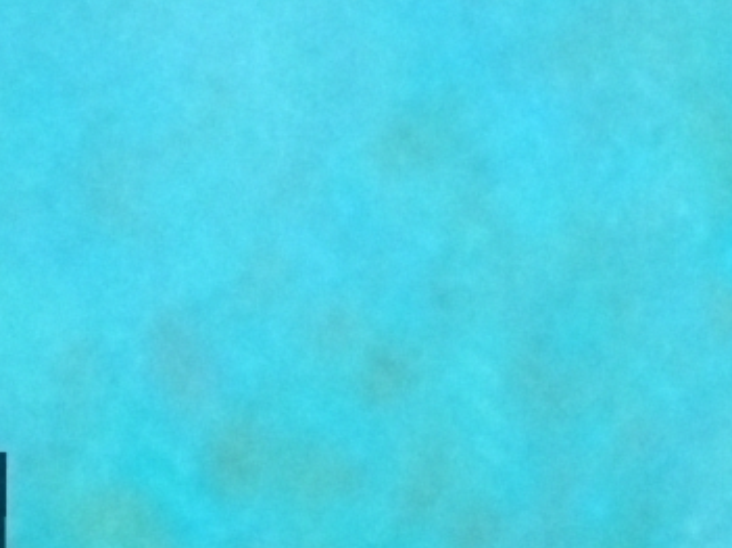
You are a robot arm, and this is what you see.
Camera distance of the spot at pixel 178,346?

~6.6 inches

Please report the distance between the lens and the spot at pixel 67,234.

~6.4 inches

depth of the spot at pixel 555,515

~7.5 inches

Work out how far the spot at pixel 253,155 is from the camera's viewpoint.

~6.7 inches

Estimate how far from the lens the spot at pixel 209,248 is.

~6.6 inches

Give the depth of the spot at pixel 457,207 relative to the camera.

~7.1 inches

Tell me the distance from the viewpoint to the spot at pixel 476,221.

~7.1 inches

